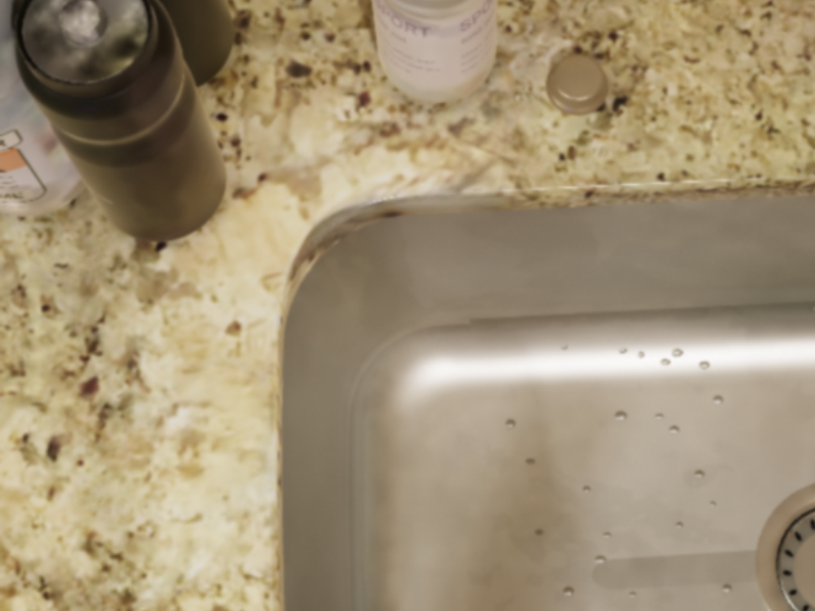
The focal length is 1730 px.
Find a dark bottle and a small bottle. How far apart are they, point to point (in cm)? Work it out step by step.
Dark bottle: pixel (155, 193), depth ~ 88.1 cm
Small bottle: pixel (443, 20), depth ~ 88.7 cm
Offset across the image ~ 17.1 cm
Depth offset = 88.7 - 88.1 = 0.6 cm
Total distance = sqrt(offset across the image**2 + depth offset**2) = sqrt(17.1**2 + 0.6**2) = 17.1 cm
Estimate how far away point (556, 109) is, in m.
0.992
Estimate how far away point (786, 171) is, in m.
0.987
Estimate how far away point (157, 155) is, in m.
0.842
